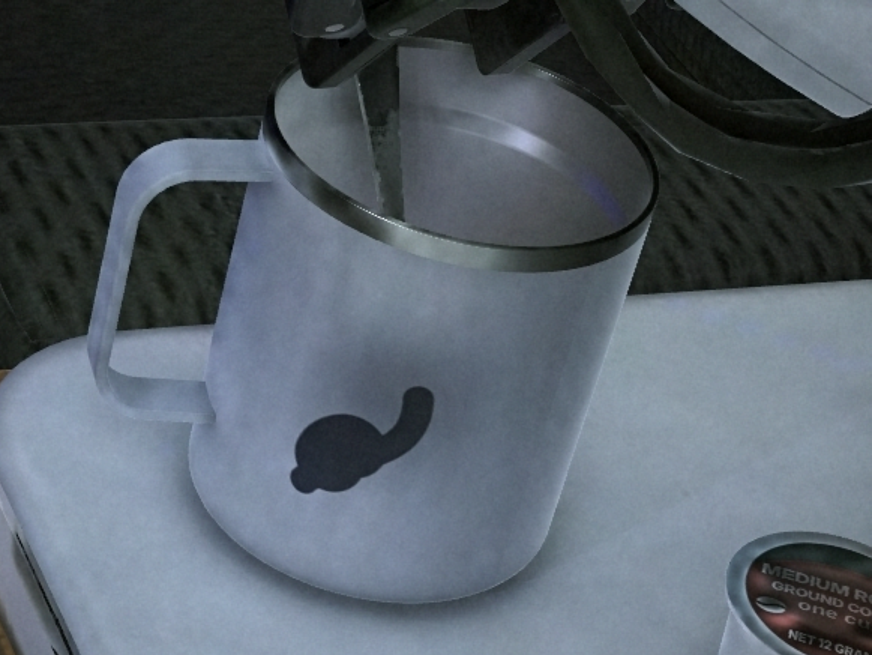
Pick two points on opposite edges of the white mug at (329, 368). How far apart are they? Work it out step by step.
Physical size ≈ 12.6 cm
Edge pixels: (265, 563), (438, 39)
Size in pixels = sqrt((438 - 265)^2 + (563 - 39)^2) = 552 px
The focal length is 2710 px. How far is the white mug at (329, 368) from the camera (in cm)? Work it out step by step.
Depth = focal length * physical size / size in pixels = 2710 * 12.6 / 552 = 61.9 cm
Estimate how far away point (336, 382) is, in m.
0.576
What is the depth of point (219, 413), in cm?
60.7
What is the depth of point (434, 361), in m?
0.567
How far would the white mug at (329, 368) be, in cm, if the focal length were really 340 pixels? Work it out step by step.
Depth = focal length * physical size / size in pixels = 340 * 12.6 / 552 = 7.8 cm
